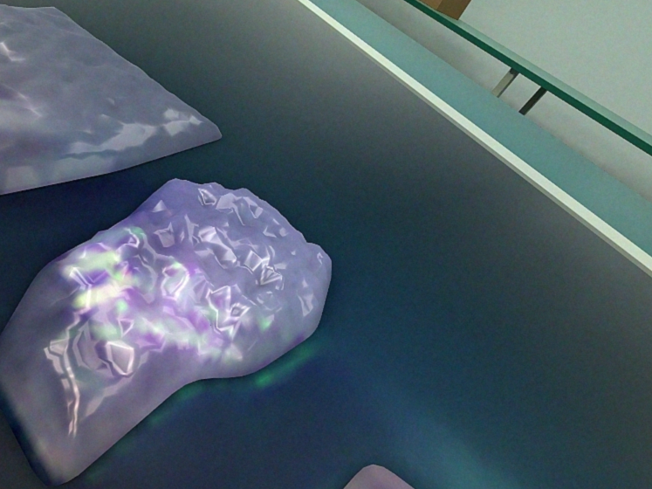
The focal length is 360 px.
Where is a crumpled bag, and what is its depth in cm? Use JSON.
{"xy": [172, 261], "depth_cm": 12.2}
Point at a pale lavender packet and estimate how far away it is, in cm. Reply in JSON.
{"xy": [47, 107], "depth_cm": 15.4}
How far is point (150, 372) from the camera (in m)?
0.10
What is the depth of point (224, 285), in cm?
12.2
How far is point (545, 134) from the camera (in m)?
0.68
